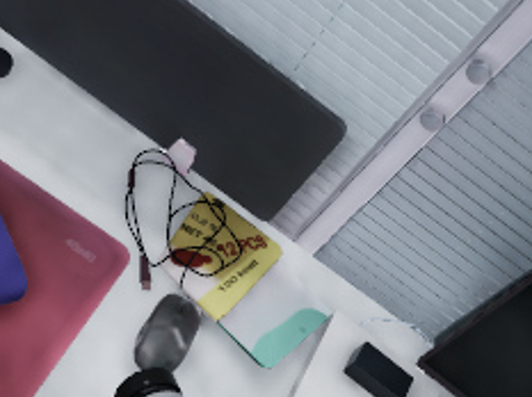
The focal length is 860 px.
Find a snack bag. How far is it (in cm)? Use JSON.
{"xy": [252, 258], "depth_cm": 123.4}
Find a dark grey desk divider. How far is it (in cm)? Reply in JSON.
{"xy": [211, 85], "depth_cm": 114.7}
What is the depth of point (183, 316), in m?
1.128
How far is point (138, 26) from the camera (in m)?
1.129
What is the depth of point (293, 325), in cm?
120.4
